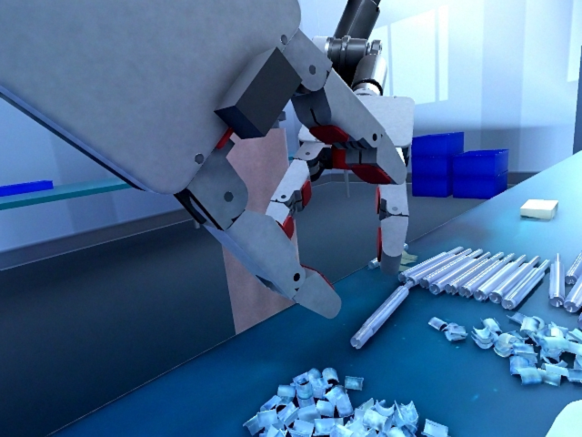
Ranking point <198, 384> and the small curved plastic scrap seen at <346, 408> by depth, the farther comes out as point <198, 384>.
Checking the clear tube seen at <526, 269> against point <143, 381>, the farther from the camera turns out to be point <143, 381>.
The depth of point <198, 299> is 1.92 meters.
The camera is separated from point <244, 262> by 0.24 meters.
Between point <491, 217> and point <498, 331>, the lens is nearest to point <498, 331>.
